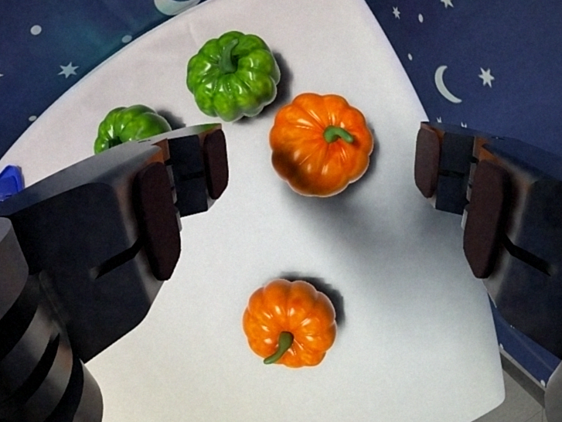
true distance the orange pumpkin at pixel <330, 131> to point <230, 185>: 11.4 centimeters.
camera depth of the green pumpkin at pixel <223, 87>: 21.2 centimeters.
range the green pumpkin at pixel <223, 87> to point <529, 379>: 64.1 centimeters.
